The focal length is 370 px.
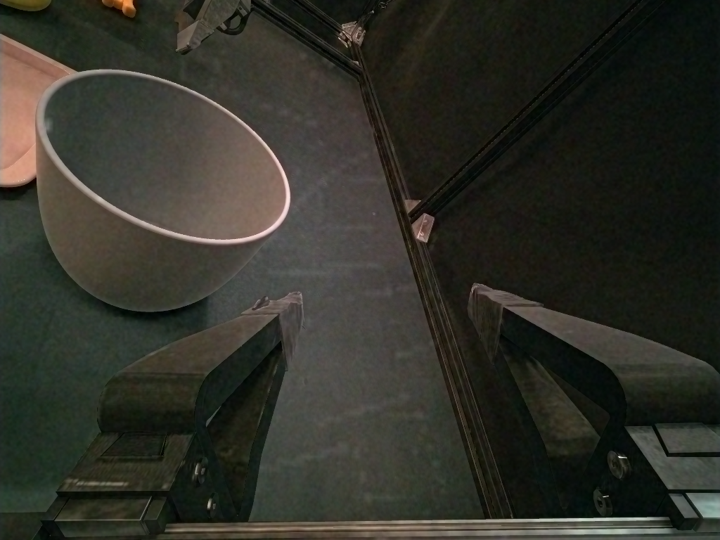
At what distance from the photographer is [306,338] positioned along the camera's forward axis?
12.57 inches

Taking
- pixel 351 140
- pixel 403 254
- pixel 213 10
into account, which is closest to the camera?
pixel 213 10

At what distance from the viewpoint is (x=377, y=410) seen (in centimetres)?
32.2

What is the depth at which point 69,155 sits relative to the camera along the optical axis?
21.3 cm

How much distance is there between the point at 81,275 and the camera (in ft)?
0.643

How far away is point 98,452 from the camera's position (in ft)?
0.225

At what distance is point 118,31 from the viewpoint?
39.9 centimetres

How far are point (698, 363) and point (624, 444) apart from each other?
0.022 metres

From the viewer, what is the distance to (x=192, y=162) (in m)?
0.269

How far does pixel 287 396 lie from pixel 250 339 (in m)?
0.197

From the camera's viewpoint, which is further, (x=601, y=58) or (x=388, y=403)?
(x=601, y=58)

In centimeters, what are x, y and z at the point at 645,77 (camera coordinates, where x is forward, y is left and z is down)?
(35.1, -26.7, -18.0)

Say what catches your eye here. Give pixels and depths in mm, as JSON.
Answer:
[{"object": "grey round container", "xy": [114, 208], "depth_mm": 156}]

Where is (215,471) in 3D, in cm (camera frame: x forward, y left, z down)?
(8.2, 3.2, 4.4)

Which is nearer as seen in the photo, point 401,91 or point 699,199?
point 699,199

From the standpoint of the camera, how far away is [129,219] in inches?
6.20

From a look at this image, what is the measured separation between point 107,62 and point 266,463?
39.4 cm

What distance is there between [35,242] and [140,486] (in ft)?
0.804
